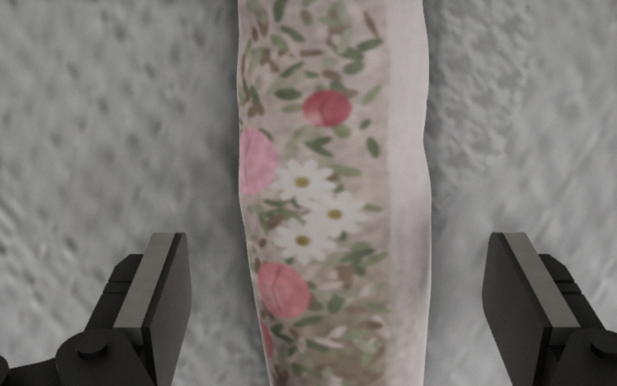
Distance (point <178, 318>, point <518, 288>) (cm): 7.1
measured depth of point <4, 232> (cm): 17.7
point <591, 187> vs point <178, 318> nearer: point <178, 318>
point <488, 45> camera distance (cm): 16.5
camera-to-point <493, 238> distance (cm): 15.1
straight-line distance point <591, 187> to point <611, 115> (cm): 1.9
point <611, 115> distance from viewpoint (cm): 16.9
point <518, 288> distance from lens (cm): 13.3
